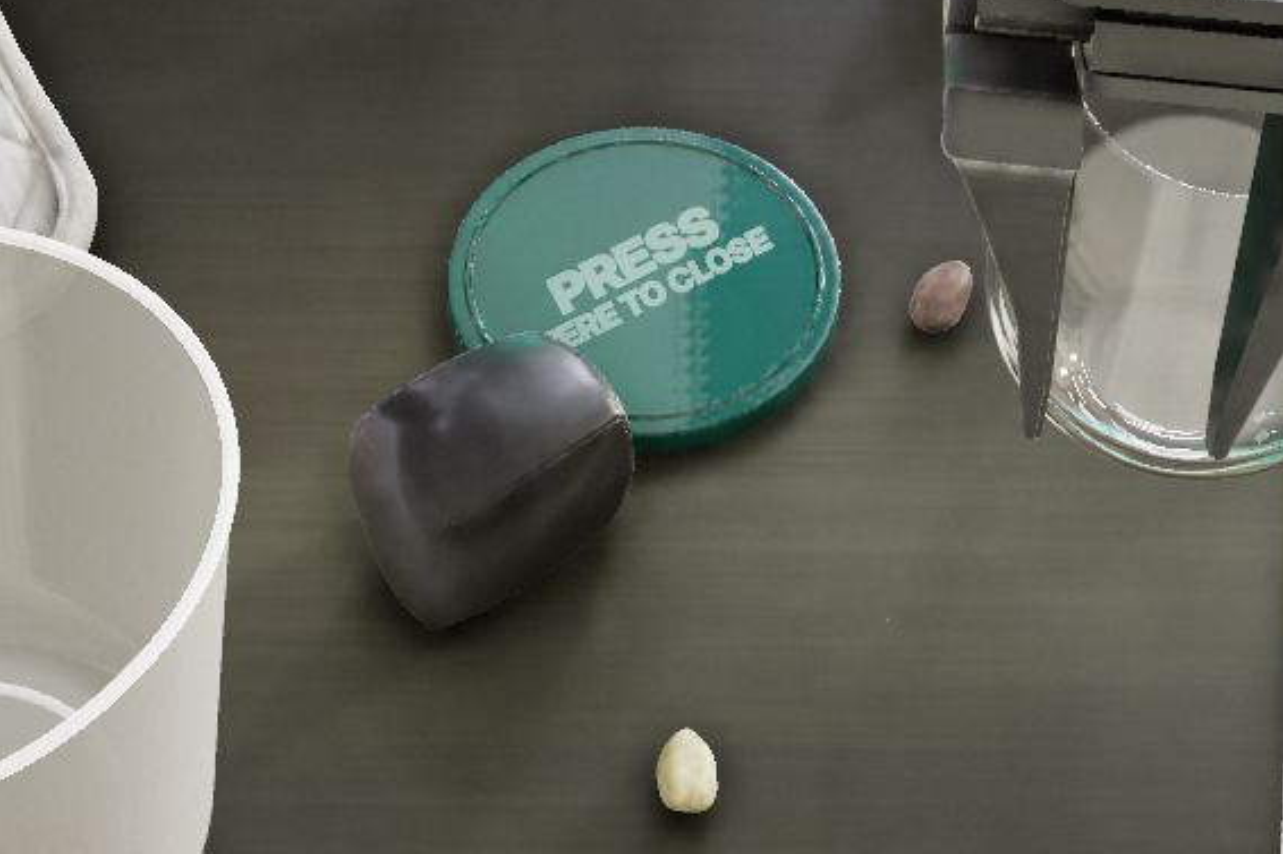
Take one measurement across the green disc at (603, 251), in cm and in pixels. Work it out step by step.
Physical size ≈ 8.9 cm
Edges: (489, 187), (815, 371)
Size in pixels = √((815 - 489)² + (371 - 187)²) = 374 px
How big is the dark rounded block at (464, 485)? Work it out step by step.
Physical size ≈ 6.0 cm
Edges: (367, 539), (618, 400)
Size in pixels = √((618 - 367)² + (539 - 400)²) = 287 px
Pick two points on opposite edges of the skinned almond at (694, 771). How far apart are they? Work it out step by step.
Physical size ≈ 1.2 cm
Edges: (657, 771), (716, 771)
Size in pixels = 716 - 657 = 59 px
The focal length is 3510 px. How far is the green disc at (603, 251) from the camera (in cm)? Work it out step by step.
Distance = focal length · physical size / size in pixels = 3510 · 8.9 / 374 = 83.5 cm
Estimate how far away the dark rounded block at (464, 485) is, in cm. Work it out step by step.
Distance = focal length · physical size / size in pixels = 3510 · 6.0 / 287 = 73.4 cm
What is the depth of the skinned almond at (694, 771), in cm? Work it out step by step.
Distance = focal length · physical size / size in pixels = 3510 · 1.2 / 59 = 71.4 cm
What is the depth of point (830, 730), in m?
0.73
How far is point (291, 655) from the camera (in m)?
0.74
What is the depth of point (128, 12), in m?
0.84
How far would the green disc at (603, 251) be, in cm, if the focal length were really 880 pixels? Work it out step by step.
Distance = focal length · physical size / size in pixels = 880 · 8.9 / 374 = 20.9 cm
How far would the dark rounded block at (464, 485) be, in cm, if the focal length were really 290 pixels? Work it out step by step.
Distance = focal length · physical size / size in pixels = 290 · 6.0 / 287 = 6.1 cm
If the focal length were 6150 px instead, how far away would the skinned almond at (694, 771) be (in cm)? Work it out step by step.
Distance = focal length · physical size / size in pixels = 6150 · 1.2 / 59 = 125.1 cm
